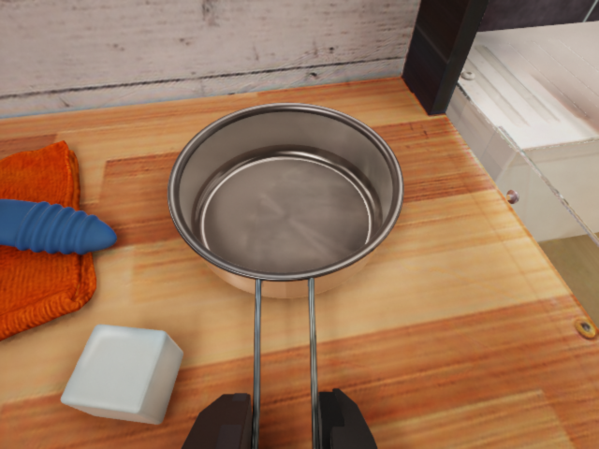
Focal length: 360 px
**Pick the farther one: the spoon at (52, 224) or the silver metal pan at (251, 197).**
The silver metal pan.

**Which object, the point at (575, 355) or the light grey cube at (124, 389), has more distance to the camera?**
The point at (575, 355).

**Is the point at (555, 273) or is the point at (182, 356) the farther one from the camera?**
The point at (555, 273).

